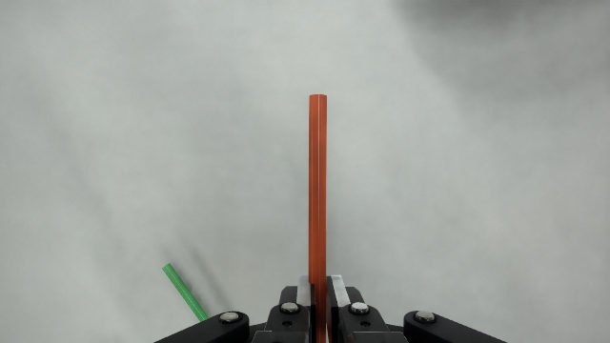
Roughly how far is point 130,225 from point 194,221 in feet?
0.257

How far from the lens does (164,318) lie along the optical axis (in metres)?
0.314

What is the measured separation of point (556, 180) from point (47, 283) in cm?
49.1

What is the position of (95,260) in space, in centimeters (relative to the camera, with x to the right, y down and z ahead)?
(-21.6, 9.2, 34.1)

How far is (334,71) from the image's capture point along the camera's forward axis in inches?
8.93

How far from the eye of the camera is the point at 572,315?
0.192m

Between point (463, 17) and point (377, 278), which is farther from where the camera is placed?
point (377, 278)

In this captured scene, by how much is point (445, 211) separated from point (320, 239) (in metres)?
0.113

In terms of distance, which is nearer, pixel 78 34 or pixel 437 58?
pixel 437 58

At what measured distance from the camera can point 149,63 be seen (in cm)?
28.5

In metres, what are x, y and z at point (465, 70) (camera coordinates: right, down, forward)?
(0.096, -0.060, 0.198)

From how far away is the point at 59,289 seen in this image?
1.210 ft

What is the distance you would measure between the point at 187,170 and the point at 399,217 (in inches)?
7.05

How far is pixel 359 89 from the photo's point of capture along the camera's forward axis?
0.728ft

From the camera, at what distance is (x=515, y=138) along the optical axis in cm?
19.2

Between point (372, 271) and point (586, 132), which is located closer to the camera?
point (586, 132)

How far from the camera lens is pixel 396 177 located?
22.0 centimetres
